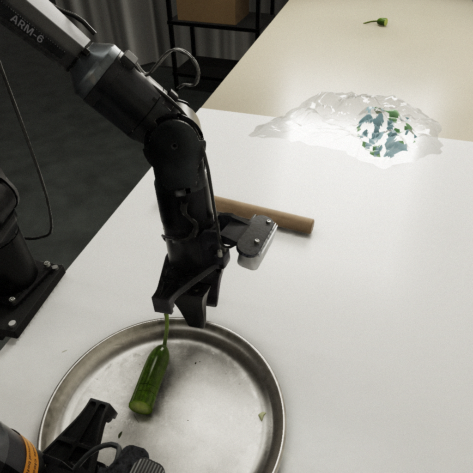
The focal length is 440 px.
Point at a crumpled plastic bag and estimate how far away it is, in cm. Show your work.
Pixel: (337, 118)
Opposite edges: (292, 108), (443, 145)
Apparent span = √((443 − 292)² + (145 − 108)²) = 155 px
True span ≈ 34.8 cm
Distance = focal length × true span / apparent span = 440 × 34.8 / 155 = 98.8 cm
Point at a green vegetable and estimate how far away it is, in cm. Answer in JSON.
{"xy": [153, 377], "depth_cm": 49.7}
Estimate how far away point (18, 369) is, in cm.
53.5
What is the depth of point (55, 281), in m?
0.630
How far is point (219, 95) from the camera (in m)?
1.144
